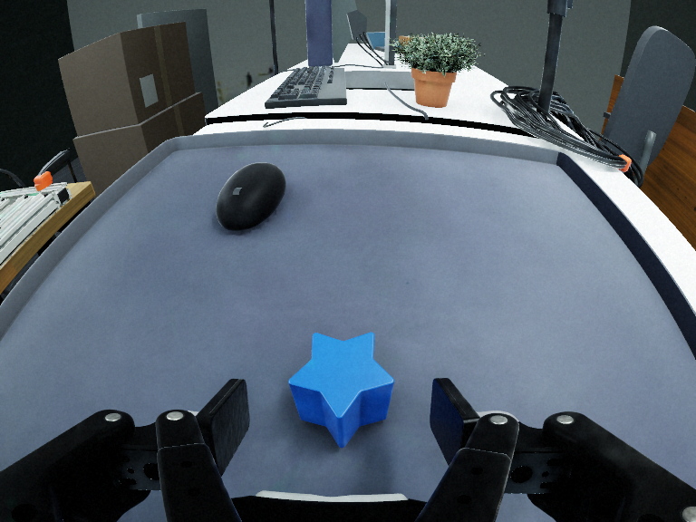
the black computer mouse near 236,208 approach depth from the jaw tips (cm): 14
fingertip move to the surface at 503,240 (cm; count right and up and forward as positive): +14, +7, +14
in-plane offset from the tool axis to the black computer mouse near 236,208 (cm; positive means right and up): -9, +10
